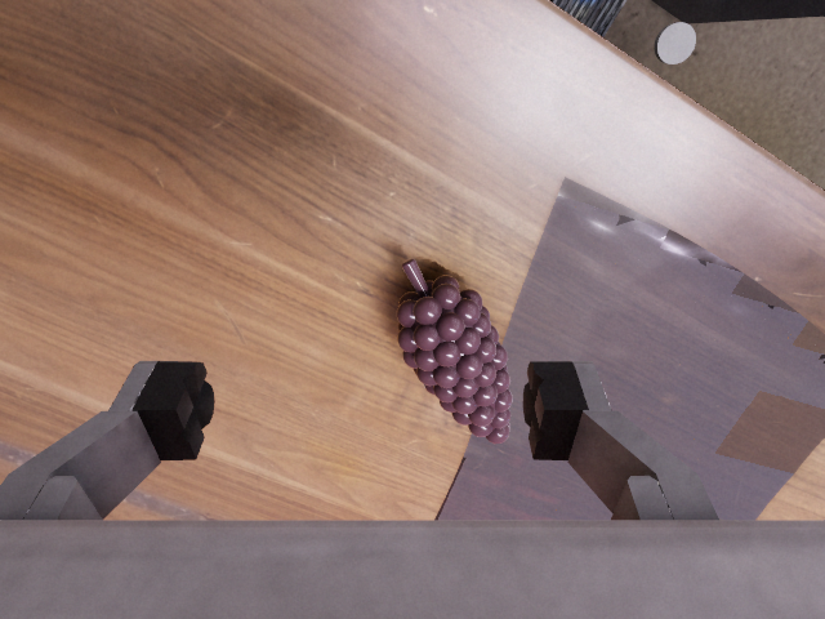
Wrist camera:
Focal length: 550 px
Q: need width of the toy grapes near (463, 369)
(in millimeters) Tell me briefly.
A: The toy grapes near (463, 369): about 58 mm.
